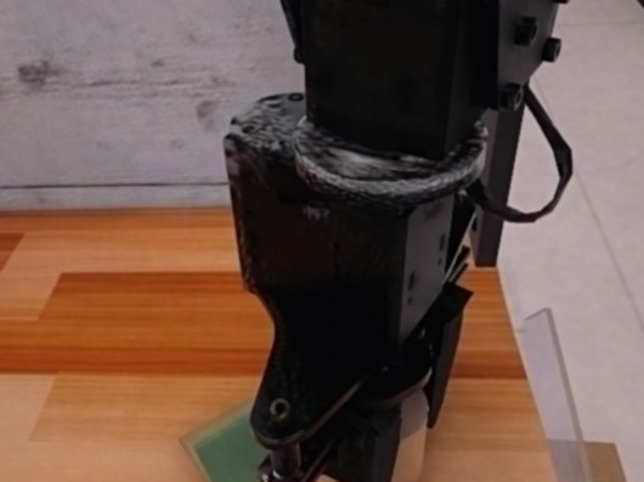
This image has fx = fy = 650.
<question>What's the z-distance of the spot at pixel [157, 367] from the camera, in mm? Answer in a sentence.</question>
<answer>It's 251 mm away.</answer>
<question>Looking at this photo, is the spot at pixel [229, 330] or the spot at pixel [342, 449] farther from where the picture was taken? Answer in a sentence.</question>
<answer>The spot at pixel [229, 330] is further.</answer>
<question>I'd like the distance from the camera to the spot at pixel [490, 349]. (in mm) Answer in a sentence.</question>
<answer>The spot at pixel [490, 349] sits about 252 mm away.</answer>
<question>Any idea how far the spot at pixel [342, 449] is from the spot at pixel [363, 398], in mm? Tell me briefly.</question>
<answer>Just about 17 mm.</answer>
